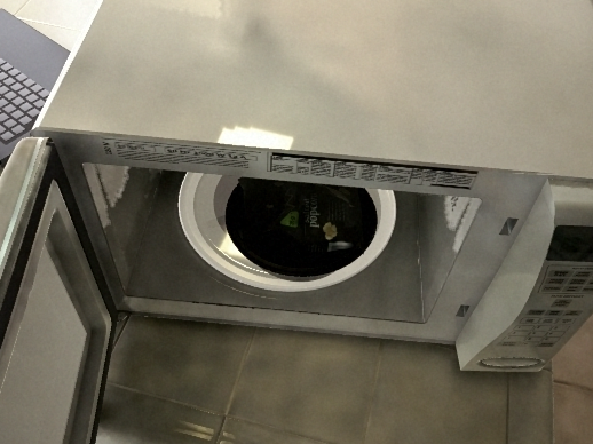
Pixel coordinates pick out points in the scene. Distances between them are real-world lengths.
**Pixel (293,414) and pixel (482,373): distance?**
23 centimeters

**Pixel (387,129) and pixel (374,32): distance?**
14 centimeters

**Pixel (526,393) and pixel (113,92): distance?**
55 centimeters

